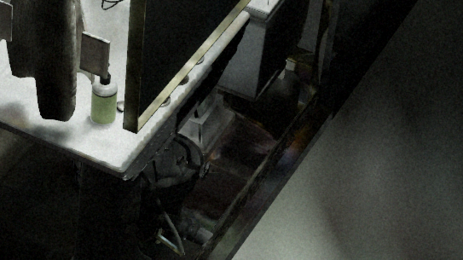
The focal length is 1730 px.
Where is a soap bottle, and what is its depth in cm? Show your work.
Pixel: (102, 117)
Edges: (91, 101), (116, 102)
Size in the image = sqrt((116 - 91)^2 + (102 - 101)^2) = 25 px
True size ≈ 6.6 cm
Distance = focal length * true size / size in the image = 1730 * 6.6 / 25 = 456.7 cm
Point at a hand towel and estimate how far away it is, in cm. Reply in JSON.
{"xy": [45, 57], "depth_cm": 437.2}
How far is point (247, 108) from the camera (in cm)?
598.4
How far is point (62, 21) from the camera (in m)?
4.280
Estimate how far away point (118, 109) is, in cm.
486.3
